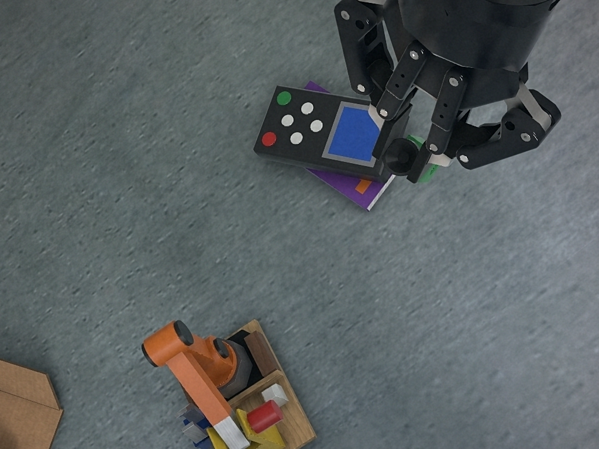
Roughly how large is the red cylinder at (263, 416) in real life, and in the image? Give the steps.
Physical size ≈ 2.4 cm
Endpoints: (250, 425), (279, 407)
Apparent size = sqrt((279 - 250)^2 + (425 - 407)^2) = 34 px
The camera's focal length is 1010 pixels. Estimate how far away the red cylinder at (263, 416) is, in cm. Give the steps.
Depth = focal length * physical size / apparent size = 1010 * 2.4 / 34 = 71.3 cm
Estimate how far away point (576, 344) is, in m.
0.683
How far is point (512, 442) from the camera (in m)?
0.678
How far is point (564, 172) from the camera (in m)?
0.727
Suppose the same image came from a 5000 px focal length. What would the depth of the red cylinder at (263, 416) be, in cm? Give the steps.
Depth = focal length * physical size / apparent size = 5000 * 2.4 / 34 = 352.9 cm
